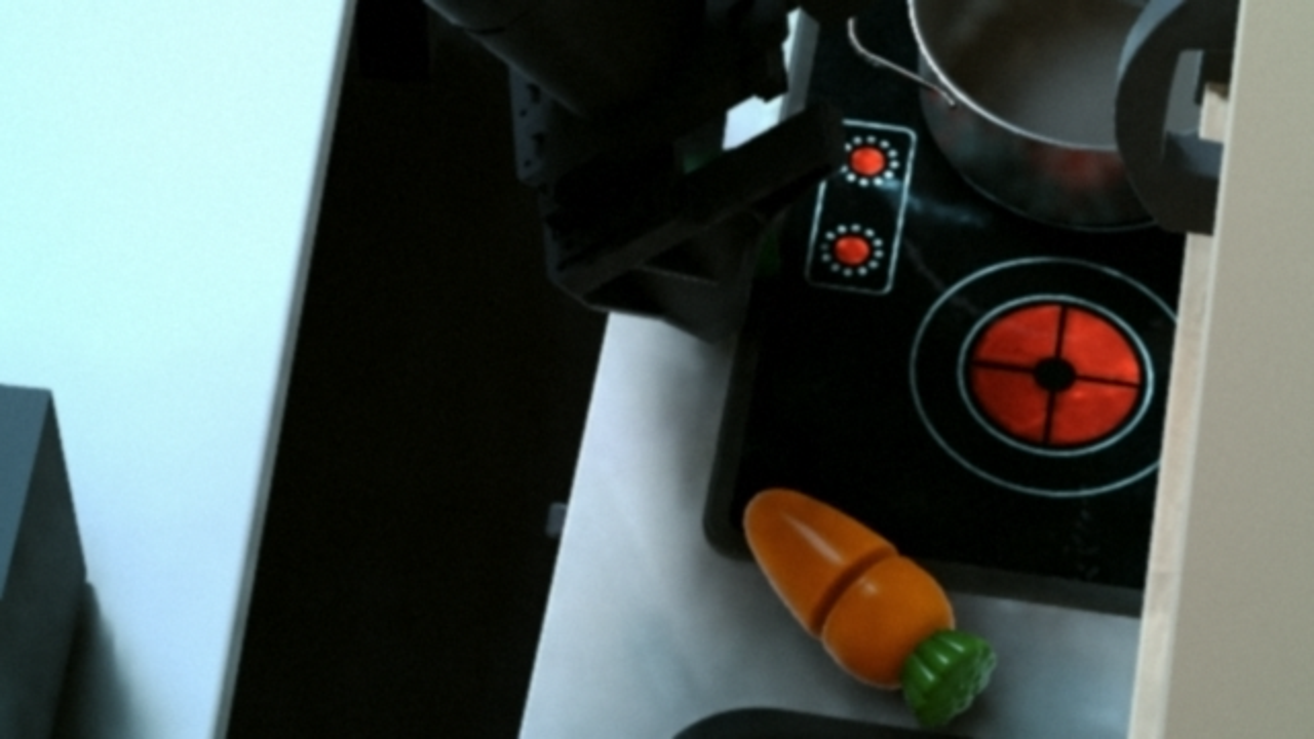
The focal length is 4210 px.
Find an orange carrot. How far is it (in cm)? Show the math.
Position in the image: (924, 649)
Edge pixels: (759, 494), (968, 703)
Apparent span = √((968 − 759)² + (703 − 494)²) = 296 px
True span ≈ 9.2 cm
Distance = focal length × true span ÷ apparent span = 4210 × 9.2 ÷ 296 = 130.9 cm
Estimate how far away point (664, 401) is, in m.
1.334
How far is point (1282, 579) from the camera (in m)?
0.821
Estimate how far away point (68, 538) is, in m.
1.389
